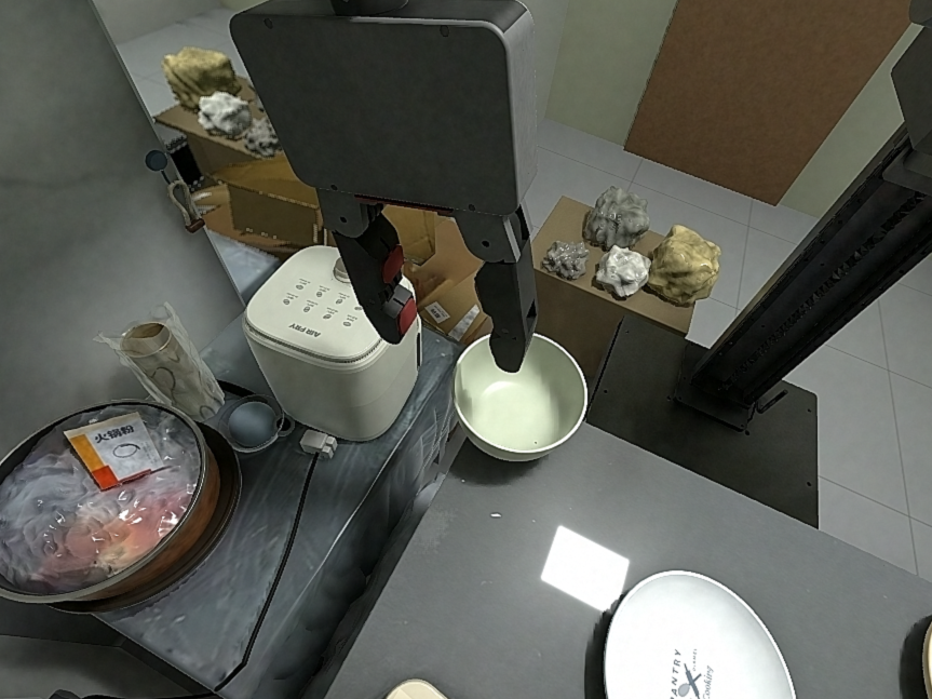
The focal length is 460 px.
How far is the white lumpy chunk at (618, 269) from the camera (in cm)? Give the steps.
Real size: about 14.4 cm
Edge pixels: (599, 261), (645, 282)
Size in pixels = sqrt((645 - 599)^2 + (282 - 261)^2) = 51 px
Distance from the camera = focal length * real size / size in pixels = 460 * 14.4 / 51 = 129.9 cm
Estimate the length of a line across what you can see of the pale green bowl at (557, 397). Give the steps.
Real size: about 14.7 cm
Edge pixels: (452, 398), (587, 395)
Size in pixels = sqrt((587 - 452)^2 + (398 - 395)^2) = 135 px
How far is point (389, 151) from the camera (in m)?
0.297
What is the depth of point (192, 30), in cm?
60.4
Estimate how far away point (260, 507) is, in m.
0.675
